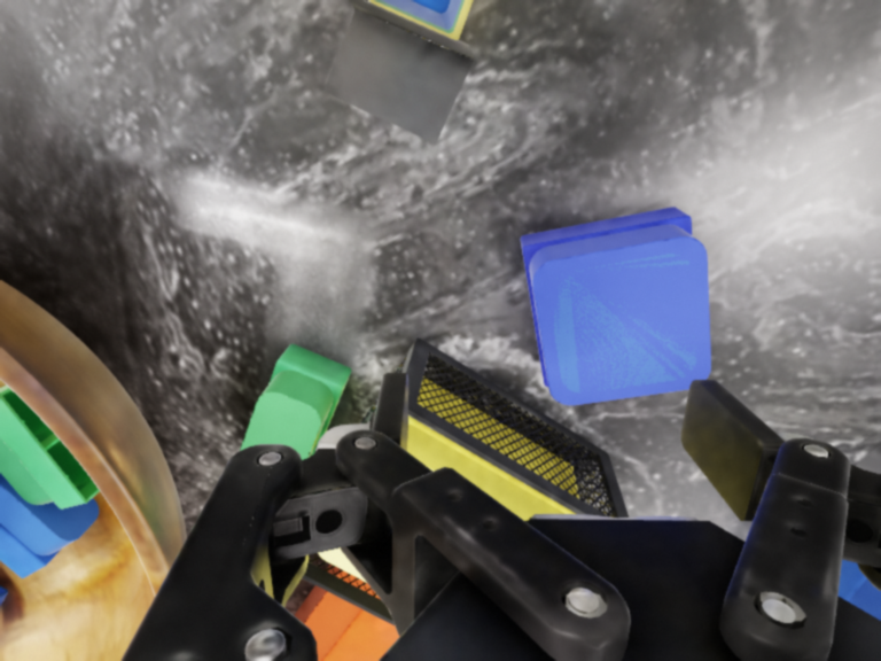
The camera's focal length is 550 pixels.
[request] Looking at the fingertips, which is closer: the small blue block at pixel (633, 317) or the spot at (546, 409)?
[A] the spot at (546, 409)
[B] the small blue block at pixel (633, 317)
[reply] B
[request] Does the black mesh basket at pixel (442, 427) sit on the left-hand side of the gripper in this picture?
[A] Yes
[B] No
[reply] A
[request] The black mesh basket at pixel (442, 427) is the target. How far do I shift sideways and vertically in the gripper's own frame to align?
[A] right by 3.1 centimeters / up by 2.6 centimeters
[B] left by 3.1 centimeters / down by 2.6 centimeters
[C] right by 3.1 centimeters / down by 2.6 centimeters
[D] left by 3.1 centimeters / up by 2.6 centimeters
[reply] B
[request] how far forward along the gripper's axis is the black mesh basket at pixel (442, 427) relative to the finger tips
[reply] 2.2 centimeters
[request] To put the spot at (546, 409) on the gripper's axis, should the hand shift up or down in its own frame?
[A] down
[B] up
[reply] A
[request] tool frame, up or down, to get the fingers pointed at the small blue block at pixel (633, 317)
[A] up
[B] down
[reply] A
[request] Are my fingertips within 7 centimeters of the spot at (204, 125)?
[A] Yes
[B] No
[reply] B
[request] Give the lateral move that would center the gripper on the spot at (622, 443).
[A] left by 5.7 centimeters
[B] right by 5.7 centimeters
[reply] B
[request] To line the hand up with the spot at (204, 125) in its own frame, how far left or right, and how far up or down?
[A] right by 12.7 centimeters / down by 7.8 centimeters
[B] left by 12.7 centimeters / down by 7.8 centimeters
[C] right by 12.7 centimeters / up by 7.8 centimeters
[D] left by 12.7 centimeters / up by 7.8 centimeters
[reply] D
